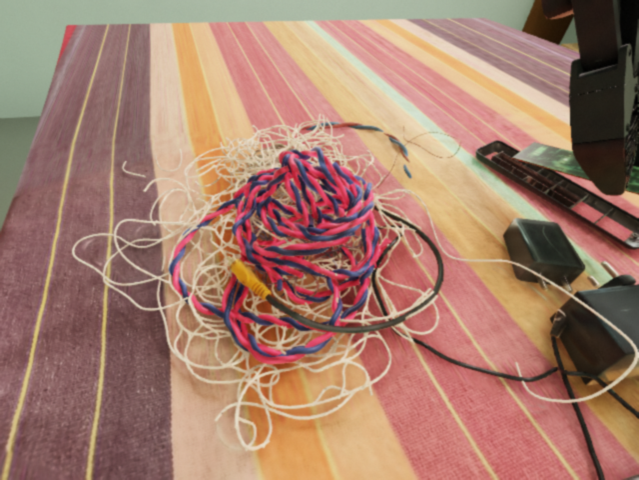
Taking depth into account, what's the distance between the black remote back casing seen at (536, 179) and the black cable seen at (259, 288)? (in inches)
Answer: 13.2
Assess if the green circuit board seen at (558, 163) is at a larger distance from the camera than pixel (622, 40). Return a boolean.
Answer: true
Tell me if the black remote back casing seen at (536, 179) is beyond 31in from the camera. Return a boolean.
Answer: false
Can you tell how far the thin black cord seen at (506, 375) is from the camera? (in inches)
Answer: 8.5
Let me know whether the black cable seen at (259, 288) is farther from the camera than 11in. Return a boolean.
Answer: false
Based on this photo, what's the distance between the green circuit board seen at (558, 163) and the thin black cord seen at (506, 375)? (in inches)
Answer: 6.8
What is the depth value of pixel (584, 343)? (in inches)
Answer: 8.6
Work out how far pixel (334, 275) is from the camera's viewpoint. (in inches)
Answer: 9.1
